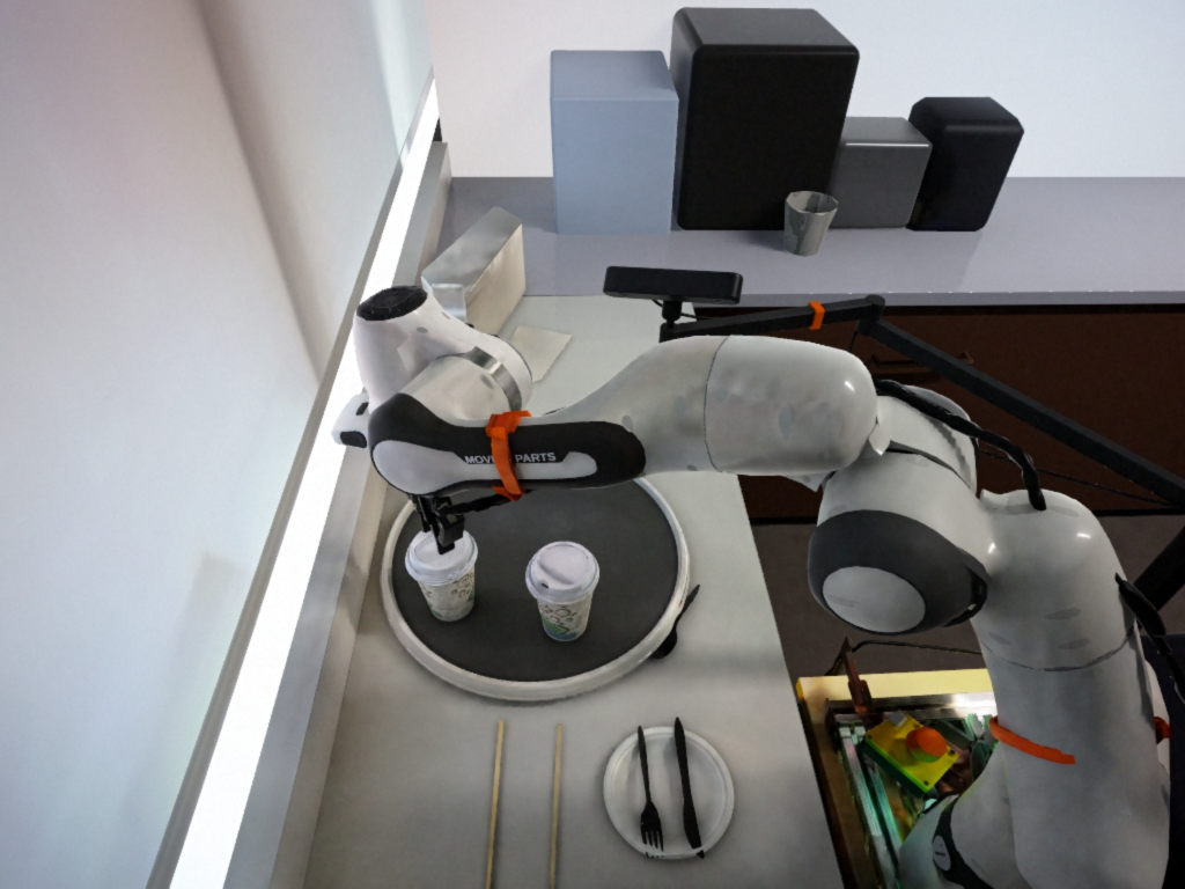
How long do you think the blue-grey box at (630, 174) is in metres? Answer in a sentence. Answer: The actual length of the blue-grey box at (630, 174) is close to 0.46 metres.
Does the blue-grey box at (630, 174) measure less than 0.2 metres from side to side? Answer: No.
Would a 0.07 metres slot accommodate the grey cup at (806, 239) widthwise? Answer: No.
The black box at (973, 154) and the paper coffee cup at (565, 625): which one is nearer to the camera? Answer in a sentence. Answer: Looking at the black box at (973, 154) and the paper coffee cup at (565, 625), what sits nearer the lens is the paper coffee cup.
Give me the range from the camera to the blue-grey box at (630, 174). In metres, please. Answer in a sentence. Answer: Looking through the camera, the blue-grey box at (630, 174) is about 1.75 metres away.
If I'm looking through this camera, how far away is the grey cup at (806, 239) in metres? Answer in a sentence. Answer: In this image, the depth of the grey cup at (806, 239) is roughly 1.75 metres.
